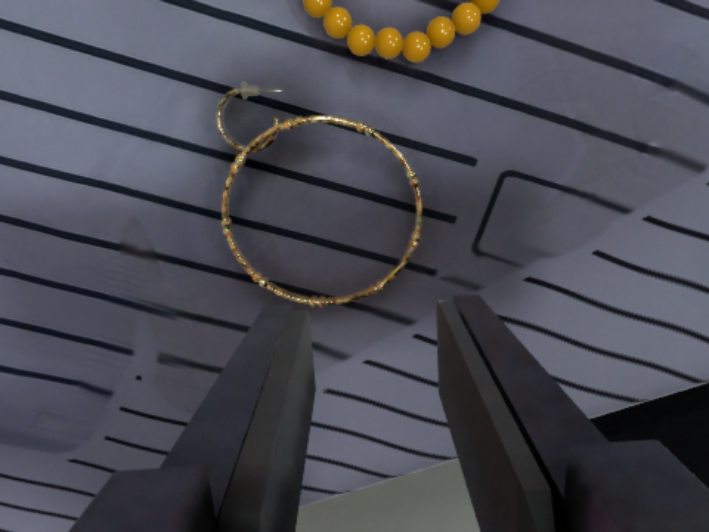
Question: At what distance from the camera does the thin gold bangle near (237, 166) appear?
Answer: About 14.3 centimetres

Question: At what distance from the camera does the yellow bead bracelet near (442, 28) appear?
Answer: About 12.8 centimetres

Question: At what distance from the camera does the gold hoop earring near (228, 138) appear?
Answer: About 14.3 centimetres

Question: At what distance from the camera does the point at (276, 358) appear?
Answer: About 6.1 centimetres

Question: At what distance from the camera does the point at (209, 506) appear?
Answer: About 3.5 centimetres

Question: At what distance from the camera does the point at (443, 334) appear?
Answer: About 7.1 centimetres

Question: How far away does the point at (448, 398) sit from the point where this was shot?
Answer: About 7.0 centimetres

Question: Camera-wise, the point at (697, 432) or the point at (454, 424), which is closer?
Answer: The point at (454, 424)

